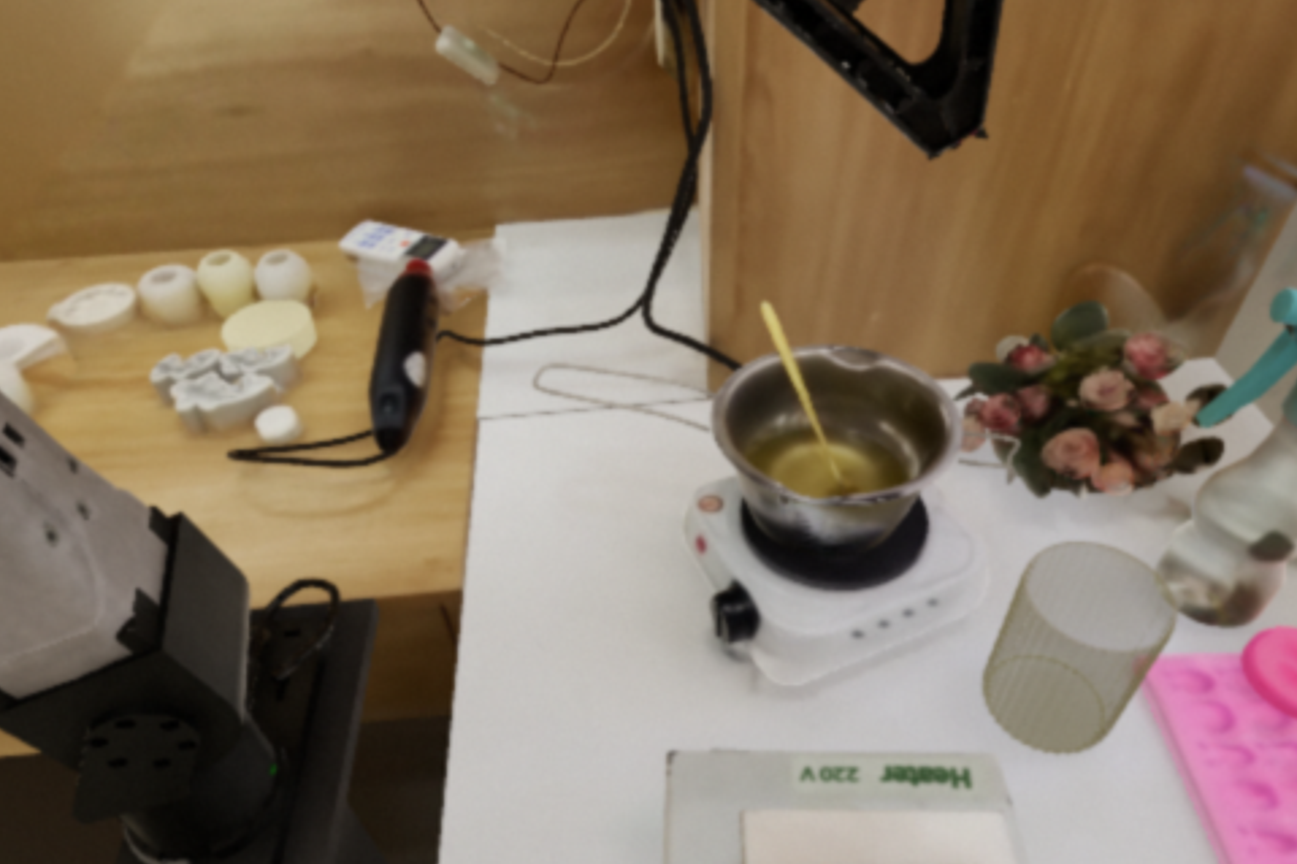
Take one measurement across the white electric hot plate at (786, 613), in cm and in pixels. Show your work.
Actual size ≈ 14.7 cm
Opposite edges: (704, 579), (987, 587)
Apparent size = √((987 − 704)² + (587 − 579)²) = 283 px
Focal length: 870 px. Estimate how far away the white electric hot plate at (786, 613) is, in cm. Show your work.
Distance = focal length × actual size / apparent size = 870 × 14.7 / 283 = 45.2 cm
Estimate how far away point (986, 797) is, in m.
0.338
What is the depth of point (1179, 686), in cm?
43.5
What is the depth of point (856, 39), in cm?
17.5
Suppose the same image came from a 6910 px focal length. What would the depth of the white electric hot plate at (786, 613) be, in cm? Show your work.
Distance = focal length × actual size / apparent size = 6910 × 14.7 / 283 = 358.9 cm
